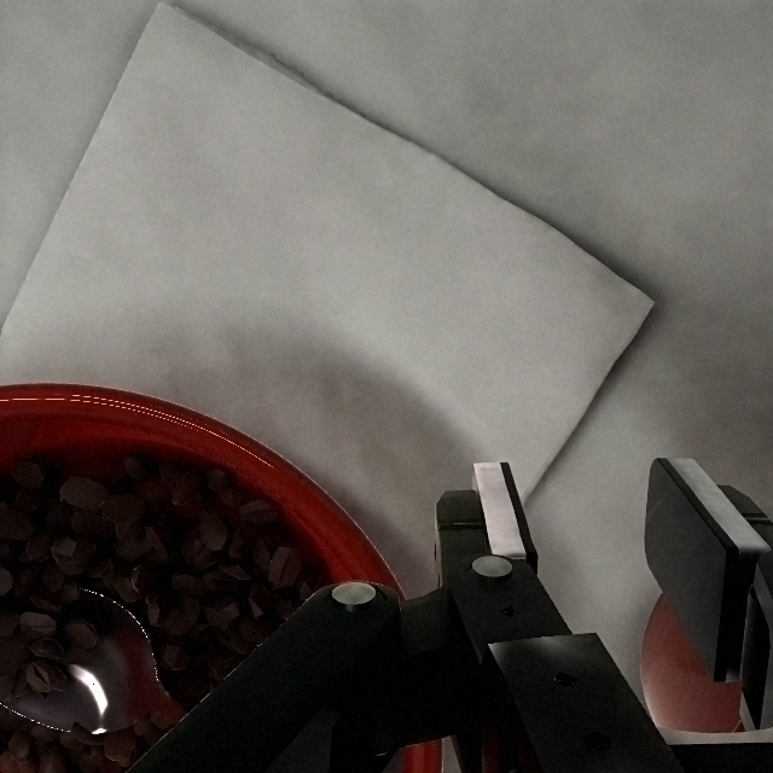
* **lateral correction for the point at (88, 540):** Left
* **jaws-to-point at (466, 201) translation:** Left 1 inch, up 2 inches, forward 3 inches
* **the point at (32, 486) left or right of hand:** Left
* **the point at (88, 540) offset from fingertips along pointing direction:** 2 inches
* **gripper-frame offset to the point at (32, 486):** Left 5 inches, down 1 inch, forward 3 inches
